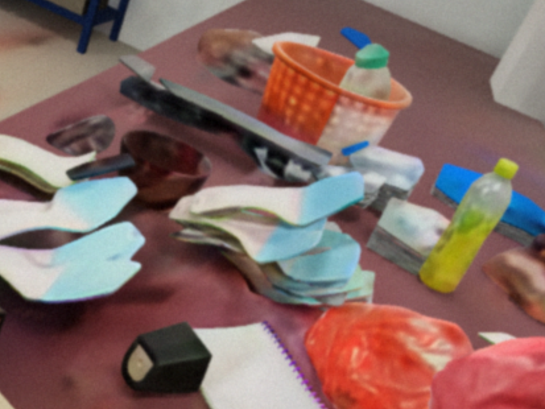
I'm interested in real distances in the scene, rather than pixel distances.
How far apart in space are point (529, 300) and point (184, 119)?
681 millimetres

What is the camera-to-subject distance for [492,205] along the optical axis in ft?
4.184

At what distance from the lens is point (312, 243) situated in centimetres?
98.1

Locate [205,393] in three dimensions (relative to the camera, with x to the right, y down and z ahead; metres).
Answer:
(-0.070, 0.199, 0.826)

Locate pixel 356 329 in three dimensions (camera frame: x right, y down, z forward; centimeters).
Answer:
(9.7, 14.6, 94.0)

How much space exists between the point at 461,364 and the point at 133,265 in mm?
345

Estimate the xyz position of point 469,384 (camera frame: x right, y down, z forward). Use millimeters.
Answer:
(161, 149, 674)

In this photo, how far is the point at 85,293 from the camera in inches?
31.46

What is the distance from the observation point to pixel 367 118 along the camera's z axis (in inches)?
62.26

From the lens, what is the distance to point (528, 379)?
661mm

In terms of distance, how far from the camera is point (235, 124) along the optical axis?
1.466 m

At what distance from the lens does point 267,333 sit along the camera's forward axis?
3.193ft

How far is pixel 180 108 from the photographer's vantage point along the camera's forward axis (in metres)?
1.467

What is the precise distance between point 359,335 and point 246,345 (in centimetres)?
13.1

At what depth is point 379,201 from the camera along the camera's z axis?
1.550 m
